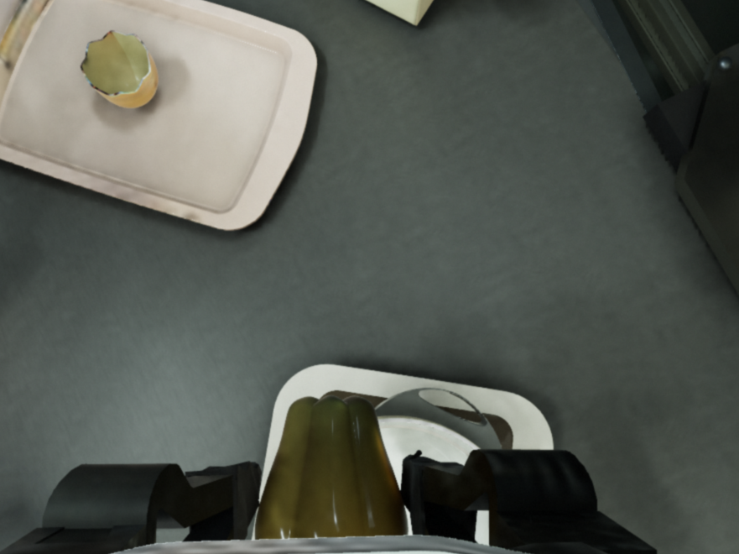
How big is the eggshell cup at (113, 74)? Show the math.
Actual size ≈ 4.3 cm
Endpoints: (92, 86), (150, 55)
Size in the image = √((150 − 92)² + (86 − 55)²) = 66 px
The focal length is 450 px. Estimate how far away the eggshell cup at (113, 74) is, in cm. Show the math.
Distance = focal length × actual size / size in the image = 450 × 4.3 / 66 = 29.3 cm
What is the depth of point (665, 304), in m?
0.297
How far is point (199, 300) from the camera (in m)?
0.299
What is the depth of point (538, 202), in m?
0.305
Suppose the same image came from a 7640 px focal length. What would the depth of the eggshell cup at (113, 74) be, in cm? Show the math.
Distance = focal length × actual size / size in the image = 7640 × 4.3 / 66 = 497.8 cm
